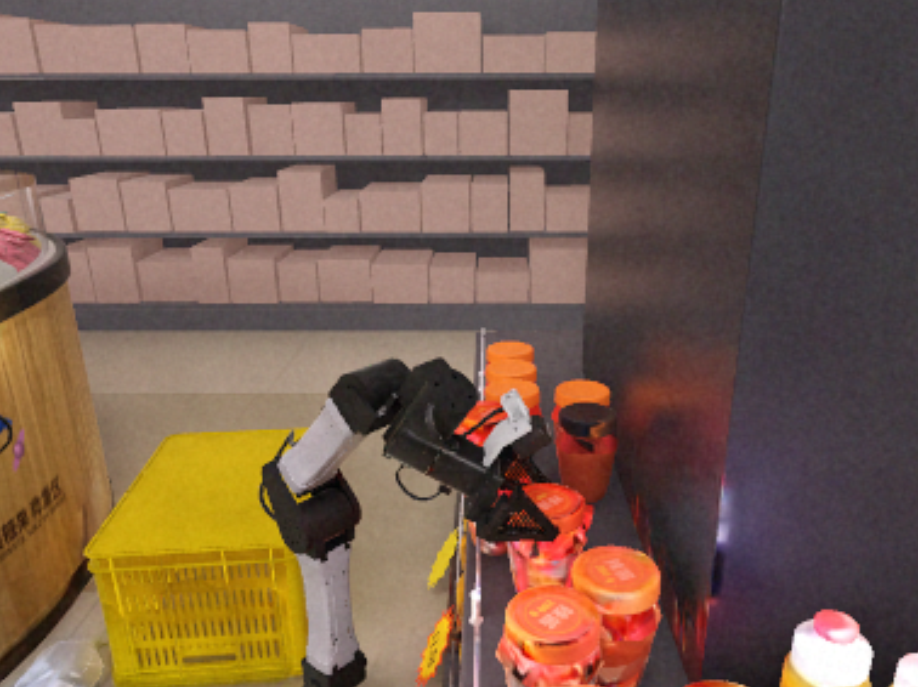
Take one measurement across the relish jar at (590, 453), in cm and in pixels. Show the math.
Actual size ≈ 8.5 cm
Opposite edges: (556, 453), (616, 453)
Apparent size = 616 - 556 = 60 px
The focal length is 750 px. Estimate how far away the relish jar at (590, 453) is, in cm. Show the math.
Distance = focal length · actual size / apparent size = 750 · 8.5 / 60 = 106.2 cm
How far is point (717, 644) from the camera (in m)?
0.72
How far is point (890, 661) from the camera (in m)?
0.73
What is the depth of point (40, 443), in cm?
150.9
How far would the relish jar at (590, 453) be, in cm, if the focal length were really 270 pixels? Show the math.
Distance = focal length · actual size / apparent size = 270 · 8.5 / 60 = 38.2 cm
